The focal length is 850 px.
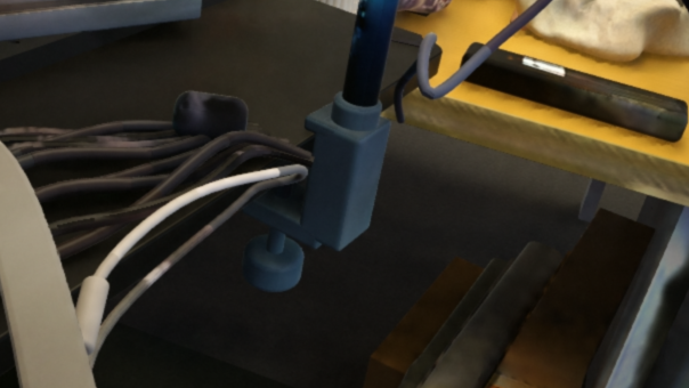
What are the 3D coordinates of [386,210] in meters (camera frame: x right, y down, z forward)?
(0.095, 0.038, 1.948)

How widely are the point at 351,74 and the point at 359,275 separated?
4.356 ft

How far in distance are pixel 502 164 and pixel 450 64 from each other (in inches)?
57.27

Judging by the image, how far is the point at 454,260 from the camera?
146.2cm

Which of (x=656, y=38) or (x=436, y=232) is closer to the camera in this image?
(x=656, y=38)

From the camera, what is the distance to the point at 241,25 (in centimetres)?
54.1

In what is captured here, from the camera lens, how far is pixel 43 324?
202 millimetres

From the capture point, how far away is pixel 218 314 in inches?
61.43

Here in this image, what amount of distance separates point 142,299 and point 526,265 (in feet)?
2.312

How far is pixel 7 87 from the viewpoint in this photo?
0.422 m

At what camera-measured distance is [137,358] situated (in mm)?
1434

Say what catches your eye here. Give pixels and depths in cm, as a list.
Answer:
- thin cable (96, 301): 24.8 cm
- long black box (671, 121): 71.6 cm

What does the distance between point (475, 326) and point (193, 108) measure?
2.730ft

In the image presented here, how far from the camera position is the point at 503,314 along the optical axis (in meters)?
1.186

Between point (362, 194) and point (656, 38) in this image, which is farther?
point (656, 38)

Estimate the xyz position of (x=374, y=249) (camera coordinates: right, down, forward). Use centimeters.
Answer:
(6.4, 11.8, 181.1)

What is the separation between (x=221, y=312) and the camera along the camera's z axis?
61.69 inches

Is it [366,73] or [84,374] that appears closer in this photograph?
[84,374]
